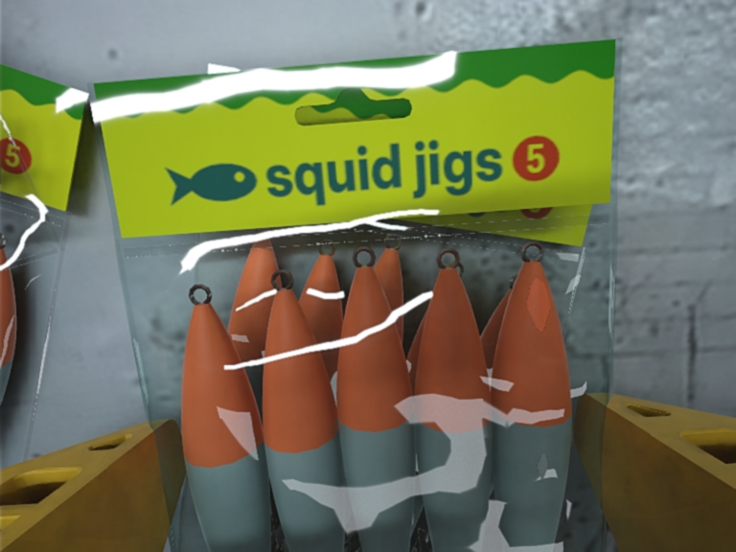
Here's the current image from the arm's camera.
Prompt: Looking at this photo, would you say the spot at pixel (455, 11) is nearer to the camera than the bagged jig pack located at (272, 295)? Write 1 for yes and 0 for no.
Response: 0

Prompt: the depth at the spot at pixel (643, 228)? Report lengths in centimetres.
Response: 11.4 centimeters

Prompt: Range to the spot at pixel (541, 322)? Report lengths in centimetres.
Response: 7.9 centimeters

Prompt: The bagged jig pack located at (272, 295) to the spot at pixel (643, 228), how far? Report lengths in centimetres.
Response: 10.2 centimeters

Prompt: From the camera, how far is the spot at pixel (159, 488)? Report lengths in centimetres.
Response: 8.5 centimeters

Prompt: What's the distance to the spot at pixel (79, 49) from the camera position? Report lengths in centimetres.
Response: 10.3 centimeters

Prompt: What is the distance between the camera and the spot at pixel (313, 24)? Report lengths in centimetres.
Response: 10.3 centimeters

